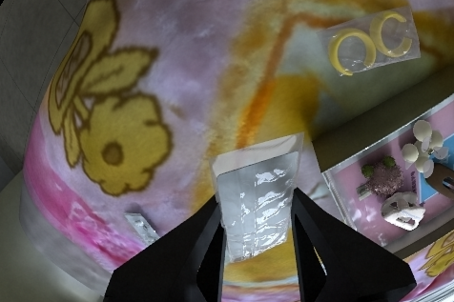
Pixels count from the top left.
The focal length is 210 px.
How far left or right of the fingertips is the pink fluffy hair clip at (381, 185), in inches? right by 4.6
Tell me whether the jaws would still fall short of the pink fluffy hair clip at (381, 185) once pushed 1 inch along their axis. Yep
